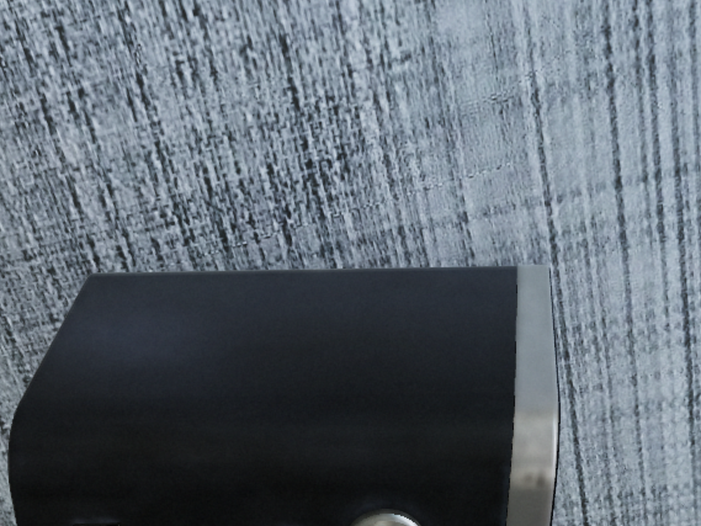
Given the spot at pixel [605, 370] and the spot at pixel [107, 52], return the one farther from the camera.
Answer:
spot at pixel [605, 370]
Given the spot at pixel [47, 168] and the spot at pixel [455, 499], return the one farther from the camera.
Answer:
spot at pixel [47, 168]
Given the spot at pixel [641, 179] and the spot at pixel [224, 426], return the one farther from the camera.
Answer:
spot at pixel [641, 179]
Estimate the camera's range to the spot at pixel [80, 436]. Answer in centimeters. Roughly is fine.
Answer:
10
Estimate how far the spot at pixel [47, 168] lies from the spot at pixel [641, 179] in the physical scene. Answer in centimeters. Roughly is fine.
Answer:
13
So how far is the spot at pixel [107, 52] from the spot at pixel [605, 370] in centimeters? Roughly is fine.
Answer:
14
